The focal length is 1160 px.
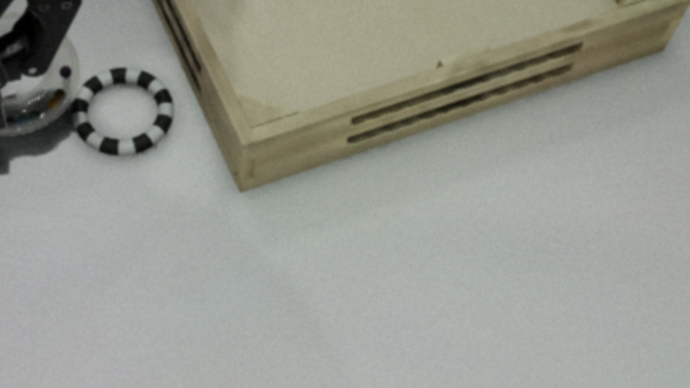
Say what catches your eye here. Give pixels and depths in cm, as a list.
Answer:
- wooden tray [354, 9]: 73.3 cm

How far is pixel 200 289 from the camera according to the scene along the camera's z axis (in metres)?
0.631

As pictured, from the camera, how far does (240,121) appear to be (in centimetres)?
62.3

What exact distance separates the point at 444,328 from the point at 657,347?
0.112 metres

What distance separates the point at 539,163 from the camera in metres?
0.693

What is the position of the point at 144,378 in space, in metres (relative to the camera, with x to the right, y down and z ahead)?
(-0.105, 0.097, 0.603)

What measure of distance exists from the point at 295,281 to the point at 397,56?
16.5 cm

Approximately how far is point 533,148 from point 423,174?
2.70 inches

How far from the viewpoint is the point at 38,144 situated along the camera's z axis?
665 mm

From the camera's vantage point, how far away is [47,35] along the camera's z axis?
53.4 centimetres

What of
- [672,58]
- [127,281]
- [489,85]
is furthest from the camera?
[672,58]

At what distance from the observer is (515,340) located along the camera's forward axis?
2.089 feet

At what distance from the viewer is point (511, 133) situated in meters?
0.702

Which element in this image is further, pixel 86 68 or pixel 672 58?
pixel 672 58

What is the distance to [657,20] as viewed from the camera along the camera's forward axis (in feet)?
2.299

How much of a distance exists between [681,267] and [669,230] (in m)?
0.023

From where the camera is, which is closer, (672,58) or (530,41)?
(530,41)

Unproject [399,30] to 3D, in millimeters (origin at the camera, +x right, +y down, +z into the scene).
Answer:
(34, -102, 728)
